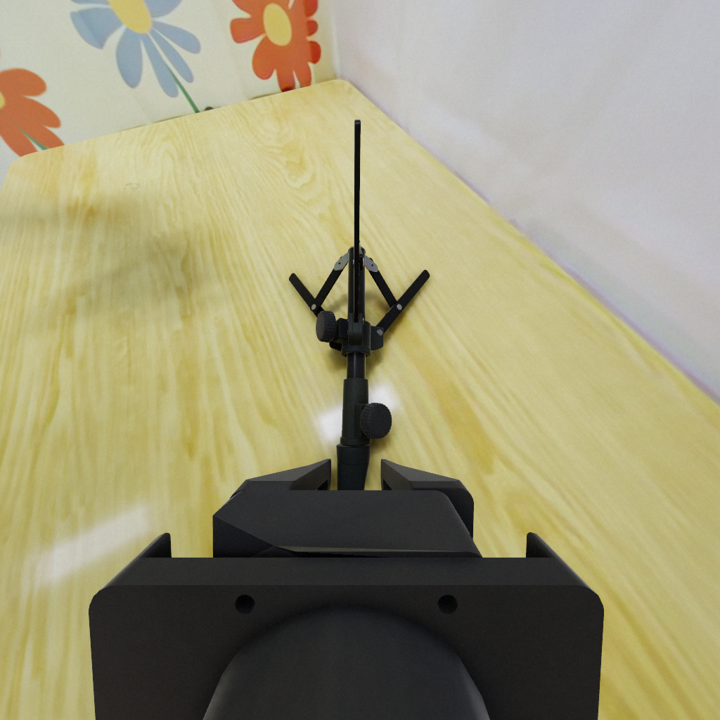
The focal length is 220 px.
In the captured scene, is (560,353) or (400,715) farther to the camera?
(560,353)

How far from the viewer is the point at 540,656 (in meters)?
0.045

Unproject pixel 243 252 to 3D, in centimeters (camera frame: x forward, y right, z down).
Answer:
(26.2, -13.7, -12.6)

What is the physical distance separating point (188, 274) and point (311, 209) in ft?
0.548

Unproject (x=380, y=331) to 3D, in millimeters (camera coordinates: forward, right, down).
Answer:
(181, 17, -23)

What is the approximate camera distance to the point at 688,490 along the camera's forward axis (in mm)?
152

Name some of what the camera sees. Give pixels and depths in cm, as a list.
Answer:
- black tabletop tripod [355,464]: 14.5 cm

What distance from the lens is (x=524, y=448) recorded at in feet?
0.544

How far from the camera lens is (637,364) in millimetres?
189

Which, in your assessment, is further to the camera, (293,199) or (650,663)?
(293,199)

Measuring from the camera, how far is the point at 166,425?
183mm

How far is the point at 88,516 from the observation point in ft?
0.521

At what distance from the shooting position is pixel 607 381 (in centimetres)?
18.4

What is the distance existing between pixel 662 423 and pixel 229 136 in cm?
65.2

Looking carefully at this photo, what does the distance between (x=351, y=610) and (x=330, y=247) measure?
0.927 ft

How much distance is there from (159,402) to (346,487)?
0.578 feet

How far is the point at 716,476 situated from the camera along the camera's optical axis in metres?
0.154

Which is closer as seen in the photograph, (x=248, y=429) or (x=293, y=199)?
(x=248, y=429)
